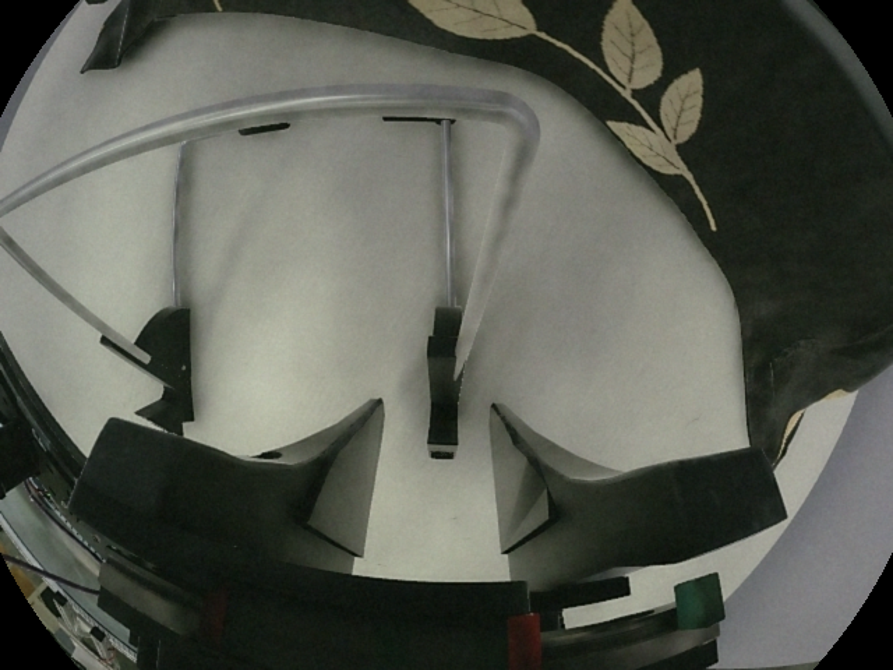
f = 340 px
What's the horizontal offset of the metal stand @ (166, 339) from the tool tip in this view? Answer in a sentence.
Answer:
Measured left/right from the fingertips, the metal stand @ (166, 339) sits 14.0 centimeters left.
How far must you still advance to be level with the surface at (215, 211)? Answer in a sentence.
Answer:
In the gripper's forward direction, the gap from the tips to the surface at (215, 211) measures 6.7 centimeters.
how far from the surface at (204, 325) are the gripper tips right now
Answer in a sentence.
Answer:
Distance from the claw tips to the surface at (204, 325) is estimated at 13.4 centimeters.
Operator check: the surface at (537, 191) left or right of TCP? Answer in a sentence.
Answer:
Relative to my fingers, the surface at (537, 191) is on my right.
How far is the surface at (537, 191) beyond where the jaws currently end, along the gripper axis? Answer in a sentence.
Answer:
The approach depth from the fingertips to the surface at (537, 191) is about 8.1 centimeters.
